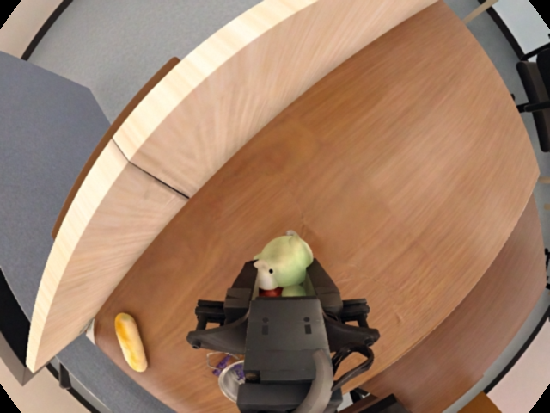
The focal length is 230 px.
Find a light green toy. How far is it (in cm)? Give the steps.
Pixel: (284, 276)
Edge pixels: (253, 263), (310, 263)
Size in the image = 310 - 253 = 57 px
Real size ≈ 3.7 cm
Distance from the camera = focal length * real size / size in the image = 230 * 3.7 / 57 = 14.9 cm
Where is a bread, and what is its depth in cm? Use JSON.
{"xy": [125, 323], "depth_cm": 21.2}
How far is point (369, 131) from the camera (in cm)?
20.6
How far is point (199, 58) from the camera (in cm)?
7.0
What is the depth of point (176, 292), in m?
0.225
